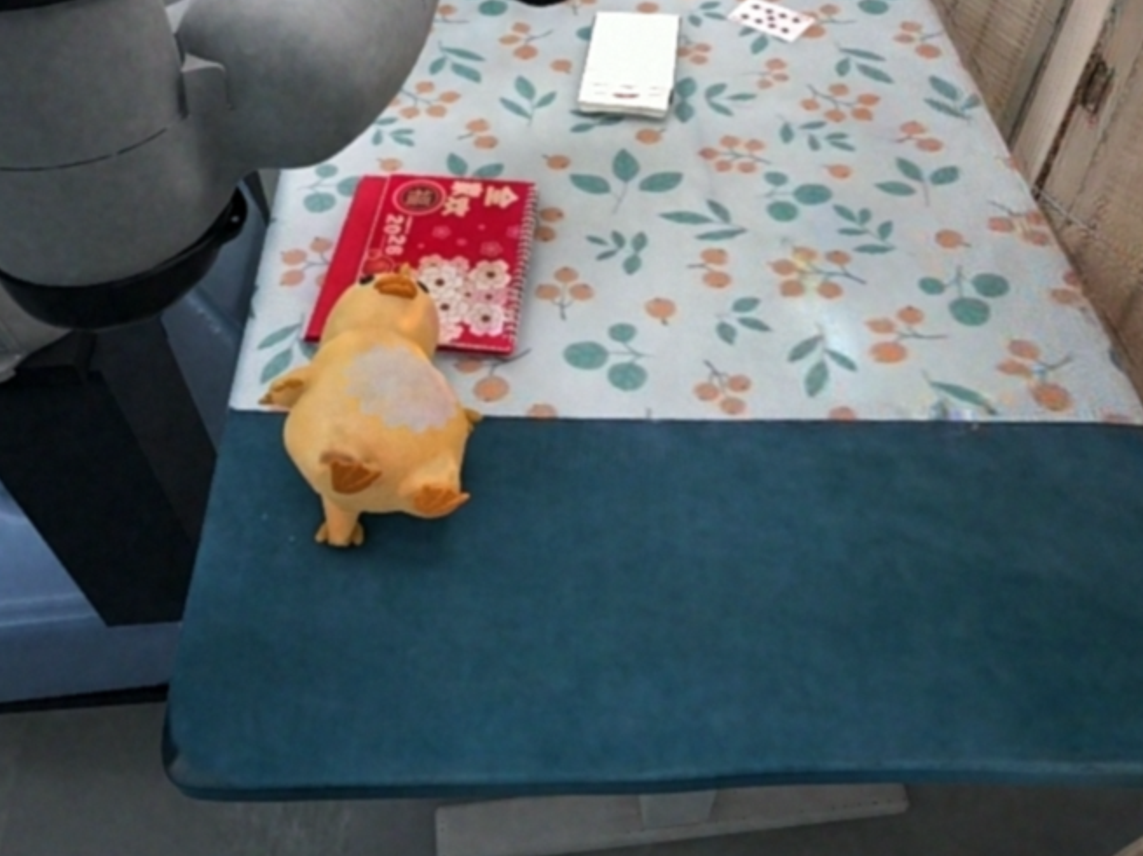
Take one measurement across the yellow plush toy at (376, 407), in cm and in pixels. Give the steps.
Actual size ≈ 12.0 cm
Opposite edges: (286, 445), (446, 378)
Size in pixels = sqrt((446 - 286)^2 + (445 - 378)^2) = 173 px
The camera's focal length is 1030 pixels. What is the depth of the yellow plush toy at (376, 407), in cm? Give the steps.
Distance = focal length * actual size / size in pixels = 1030 * 12.0 / 173 = 71.4 cm
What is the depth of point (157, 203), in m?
0.456
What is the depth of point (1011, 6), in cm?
138.0
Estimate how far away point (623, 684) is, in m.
0.664
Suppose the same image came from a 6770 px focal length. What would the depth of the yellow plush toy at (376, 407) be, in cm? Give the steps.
Distance = focal length * actual size / size in pixels = 6770 * 12.0 / 173 = 469.6 cm
